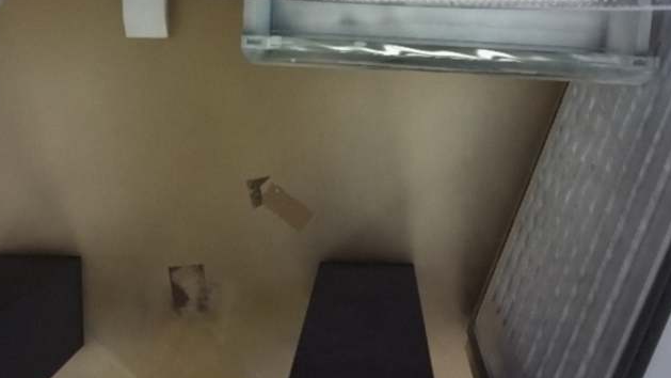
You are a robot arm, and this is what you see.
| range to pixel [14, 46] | 1.21 meters. |
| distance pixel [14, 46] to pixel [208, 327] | 0.50 meters. |
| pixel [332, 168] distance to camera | 1.21 meters. |
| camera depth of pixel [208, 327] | 1.26 meters. |
